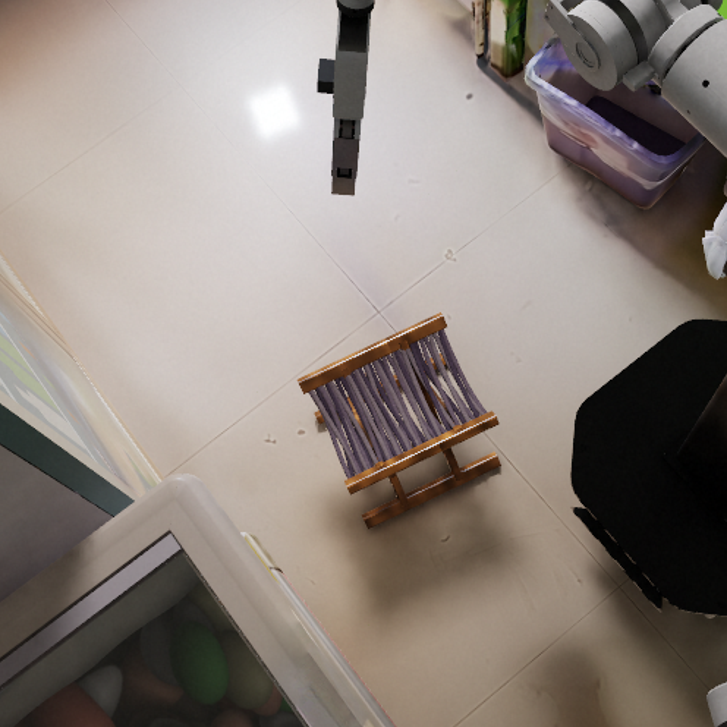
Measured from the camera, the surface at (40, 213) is 2.68 m away.
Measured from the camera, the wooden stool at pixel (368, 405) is 2.15 m away.
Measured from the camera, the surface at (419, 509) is 2.33 m away.
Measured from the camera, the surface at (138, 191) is 2.67 m away.
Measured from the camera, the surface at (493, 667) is 2.20 m away.
